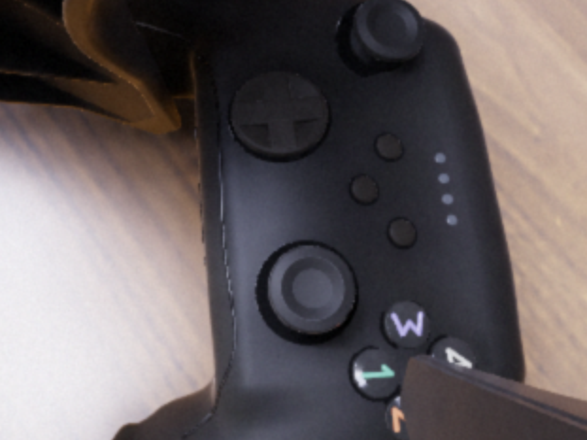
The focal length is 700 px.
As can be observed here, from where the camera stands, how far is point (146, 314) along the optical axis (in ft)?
0.64

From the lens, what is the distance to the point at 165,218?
20.3cm

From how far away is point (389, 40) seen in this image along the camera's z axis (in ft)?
0.55

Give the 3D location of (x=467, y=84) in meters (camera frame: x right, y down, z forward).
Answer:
(0.042, -0.035, 0.181)

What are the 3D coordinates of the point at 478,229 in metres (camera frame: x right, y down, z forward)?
(0.040, 0.001, 0.168)

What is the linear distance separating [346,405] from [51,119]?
4.75 inches

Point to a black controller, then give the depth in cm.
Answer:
[393,267], 16.1 cm

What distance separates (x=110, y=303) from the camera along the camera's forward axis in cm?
19.5

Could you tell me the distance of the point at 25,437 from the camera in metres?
0.18

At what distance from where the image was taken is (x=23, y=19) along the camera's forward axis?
0.14m

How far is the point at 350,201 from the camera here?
0.16 m

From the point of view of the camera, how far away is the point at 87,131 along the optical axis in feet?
0.68
